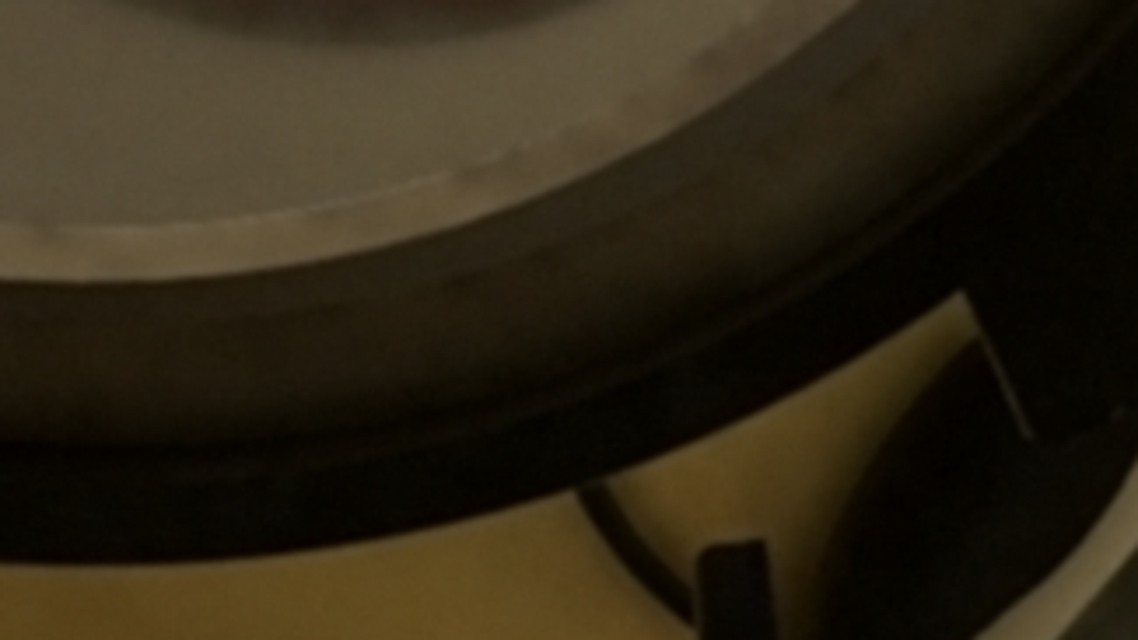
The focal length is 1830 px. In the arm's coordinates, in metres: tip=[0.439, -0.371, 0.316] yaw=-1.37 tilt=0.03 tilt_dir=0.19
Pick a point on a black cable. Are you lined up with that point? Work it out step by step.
Black cable: pixel (593, 508)
Going straight down, the gripper lands at: (862, 144)
Offset right in the image: about -0.064 m
Offset up in the image: about -0.070 m
Image right, in the arm's axes = (cos(yaw), sin(yaw)) = (cos(-1.37), sin(-1.37)) = (0.199, -0.980)
Image up, in the arm's axes = (-sin(yaw), cos(yaw)) = (0.980, 0.199)
Move = offset right * image right + offset up * image up = -0.064 * (0.199, -0.980) + (-0.070) * (0.980, 0.199) = (-0.081, 0.049) m
Target = tip + move = (0.439, -0.371) + (-0.081, 0.049) = (0.358, -0.322) m
Length of the move = sqrt((-0.081)^2 + 0.049^2) = 0.095 m
Lined up (within 0.02 m)? 0.095 >= 0.02, so no
